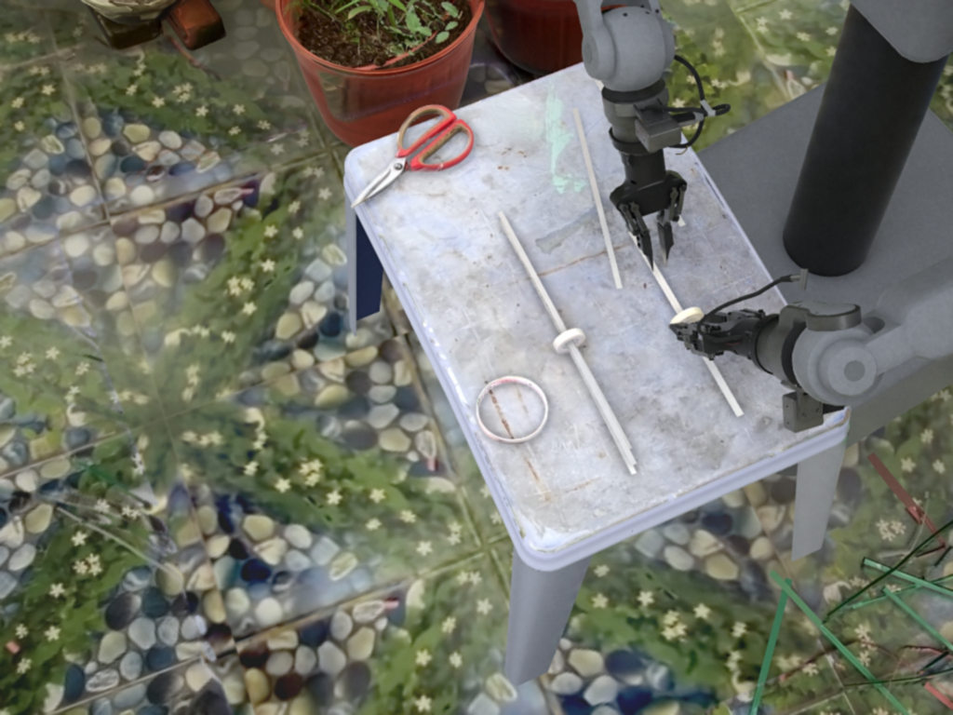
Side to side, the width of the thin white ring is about 0.09 m.
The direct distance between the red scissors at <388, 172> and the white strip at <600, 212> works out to 0.29 m.
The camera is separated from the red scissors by 1.93 m.
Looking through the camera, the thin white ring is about 1.74 m away.
